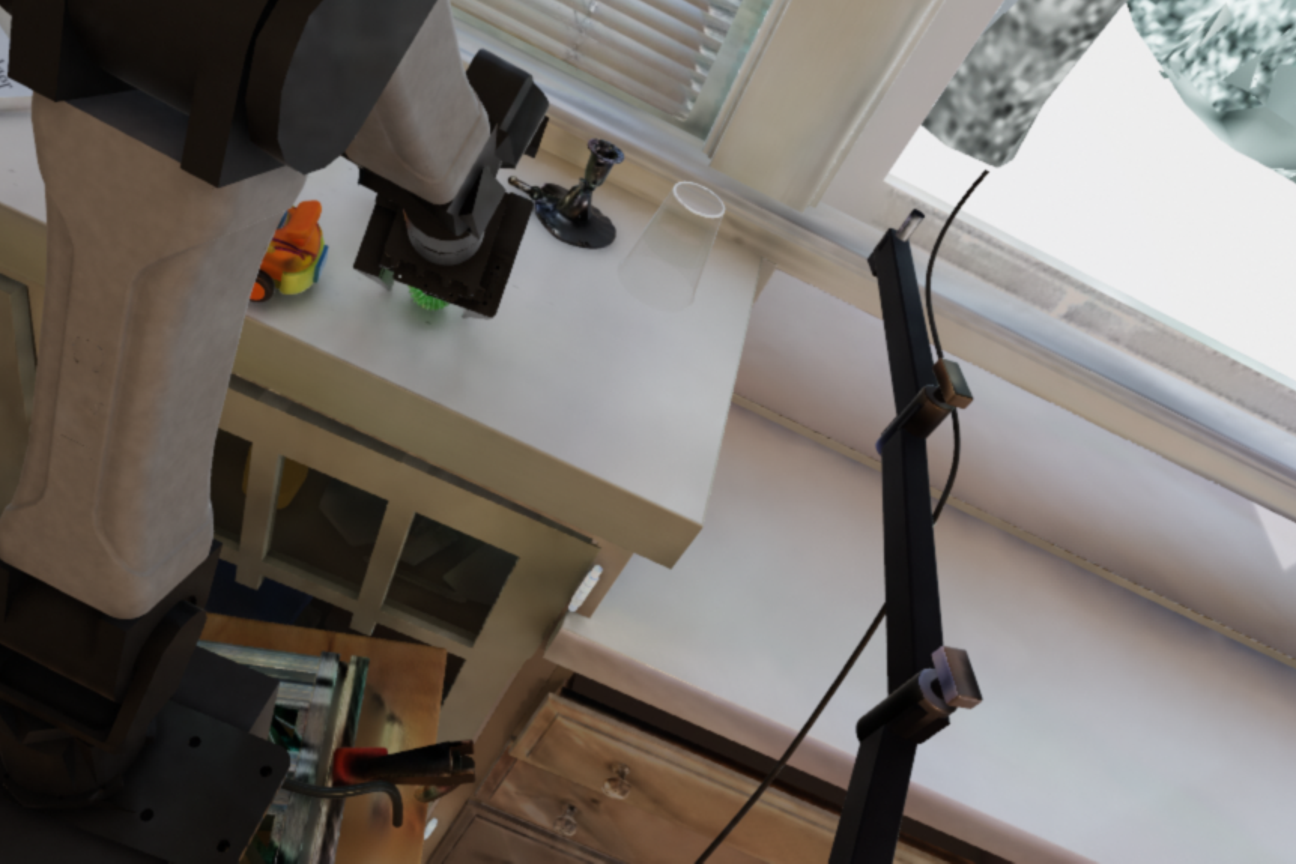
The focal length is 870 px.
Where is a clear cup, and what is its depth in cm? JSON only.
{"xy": [686, 236], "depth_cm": 83.0}
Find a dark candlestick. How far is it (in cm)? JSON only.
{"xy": [551, 200], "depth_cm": 91.3}
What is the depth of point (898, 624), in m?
0.497
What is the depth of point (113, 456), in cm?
30.6
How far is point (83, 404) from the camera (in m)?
0.296
